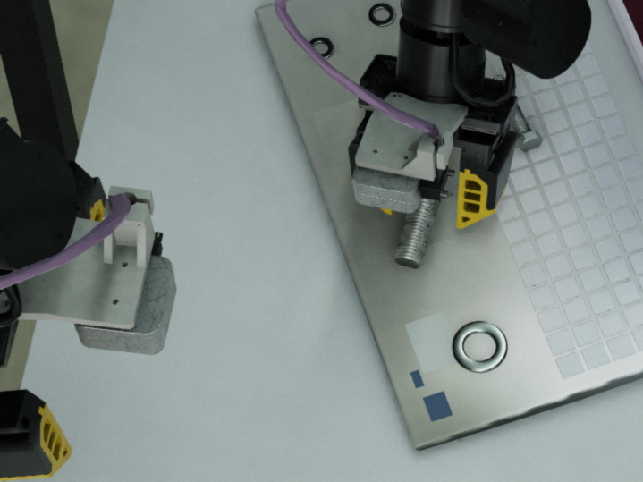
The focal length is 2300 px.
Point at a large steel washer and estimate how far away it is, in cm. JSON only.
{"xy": [499, 350], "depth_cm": 151.3}
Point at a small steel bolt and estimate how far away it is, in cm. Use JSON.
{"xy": [534, 137], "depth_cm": 157.7}
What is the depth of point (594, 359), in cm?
151.3
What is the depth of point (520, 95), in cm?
161.0
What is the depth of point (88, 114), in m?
1.61
